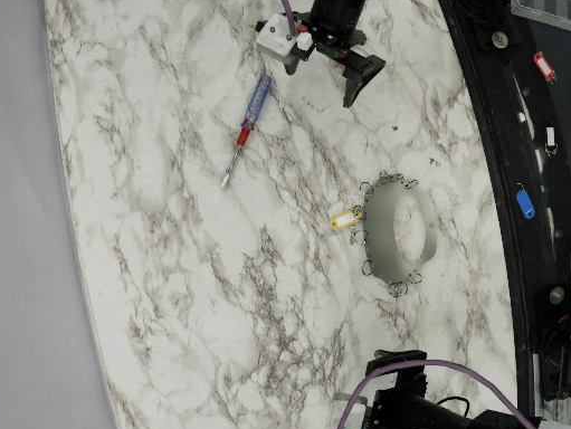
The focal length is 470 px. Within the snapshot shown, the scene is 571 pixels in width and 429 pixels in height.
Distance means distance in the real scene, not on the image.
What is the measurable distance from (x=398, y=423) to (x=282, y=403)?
0.881 feet

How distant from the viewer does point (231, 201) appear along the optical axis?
0.743m

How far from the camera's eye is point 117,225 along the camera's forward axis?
2.479ft

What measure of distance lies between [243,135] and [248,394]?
42.9 cm

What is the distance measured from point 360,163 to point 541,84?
0.353 metres

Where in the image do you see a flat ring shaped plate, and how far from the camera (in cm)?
(384, 266), 72.8 cm

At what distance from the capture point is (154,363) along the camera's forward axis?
760 millimetres

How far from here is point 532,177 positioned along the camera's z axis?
0.713 metres

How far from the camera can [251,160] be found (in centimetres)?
73.9

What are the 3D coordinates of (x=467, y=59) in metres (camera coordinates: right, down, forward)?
(0.315, -0.245, 0.722)

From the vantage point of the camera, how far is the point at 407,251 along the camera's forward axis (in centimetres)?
73.1

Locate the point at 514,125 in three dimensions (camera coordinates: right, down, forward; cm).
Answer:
(38.6, -13.1, 71.1)

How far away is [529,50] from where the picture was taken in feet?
2.310

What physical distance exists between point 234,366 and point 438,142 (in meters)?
0.488

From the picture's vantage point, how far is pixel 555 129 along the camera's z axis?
0.707 m
